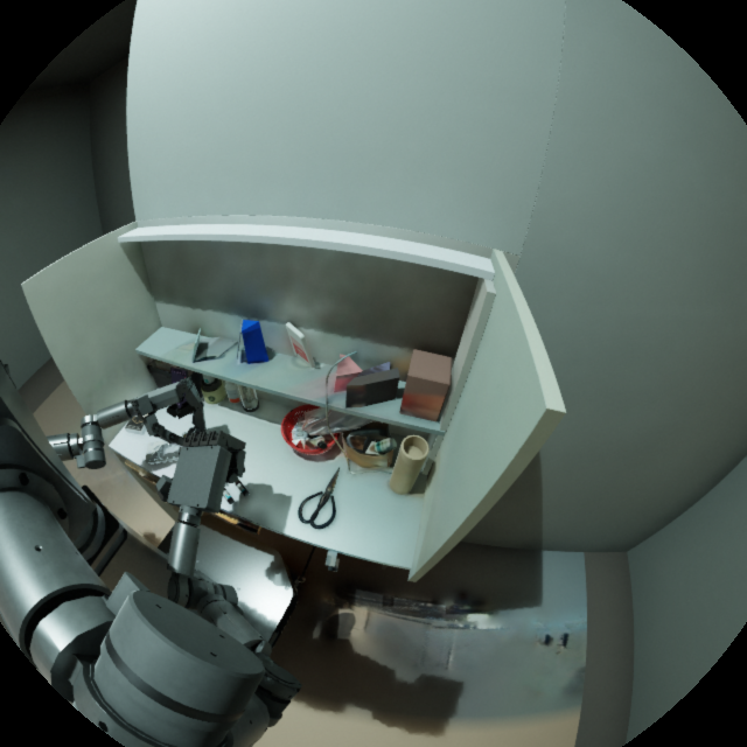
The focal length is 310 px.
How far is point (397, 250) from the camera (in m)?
0.536
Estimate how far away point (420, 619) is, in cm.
111.0
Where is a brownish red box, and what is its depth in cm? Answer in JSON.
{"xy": [416, 396], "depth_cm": 69.0}
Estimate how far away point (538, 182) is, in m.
0.450
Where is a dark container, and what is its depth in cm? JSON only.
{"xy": [360, 390], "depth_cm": 70.7}
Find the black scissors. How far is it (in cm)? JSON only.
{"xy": [328, 493], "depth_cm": 76.1}
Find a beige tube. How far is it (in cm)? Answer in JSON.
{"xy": [412, 459], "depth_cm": 65.9}
